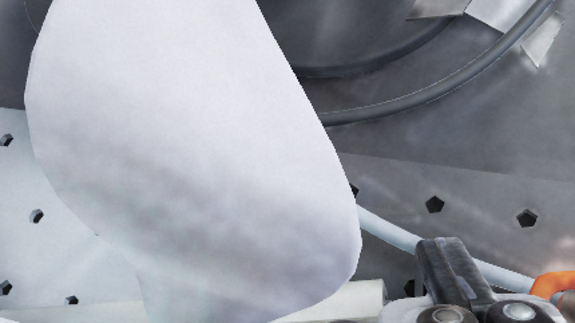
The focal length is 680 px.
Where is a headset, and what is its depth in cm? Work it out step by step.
Pixel: (198, 62)
Opposite edges: (31, 60), (359, 231)
Size in the image = √((359 - 31)² + (231 - 60)²) = 370 px
True size ≈ 2.9 cm
Distance from the camera = focal length × true size / size in the image = 680 × 2.9 / 370 = 5.3 cm
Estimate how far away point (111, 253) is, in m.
0.210
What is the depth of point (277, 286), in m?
0.075
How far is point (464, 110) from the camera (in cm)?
21.5
